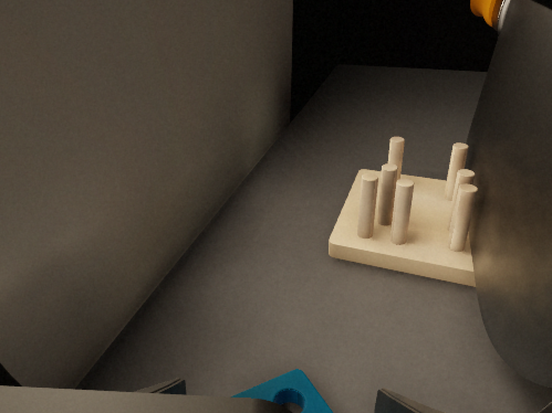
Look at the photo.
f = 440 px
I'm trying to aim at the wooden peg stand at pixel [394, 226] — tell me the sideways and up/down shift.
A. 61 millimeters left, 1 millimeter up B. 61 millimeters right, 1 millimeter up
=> B
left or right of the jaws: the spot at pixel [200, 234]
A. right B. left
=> B
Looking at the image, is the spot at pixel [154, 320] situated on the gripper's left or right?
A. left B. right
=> A
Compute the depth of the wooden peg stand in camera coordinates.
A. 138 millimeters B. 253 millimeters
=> B
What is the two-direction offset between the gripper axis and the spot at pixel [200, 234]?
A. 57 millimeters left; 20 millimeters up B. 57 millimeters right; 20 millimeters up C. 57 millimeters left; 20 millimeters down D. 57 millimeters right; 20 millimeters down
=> C
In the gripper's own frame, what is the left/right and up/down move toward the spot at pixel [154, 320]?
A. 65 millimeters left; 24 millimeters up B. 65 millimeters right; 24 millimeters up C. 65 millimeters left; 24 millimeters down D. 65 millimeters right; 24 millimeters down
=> C
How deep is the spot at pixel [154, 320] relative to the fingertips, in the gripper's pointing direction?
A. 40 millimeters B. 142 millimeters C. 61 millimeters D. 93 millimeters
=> C
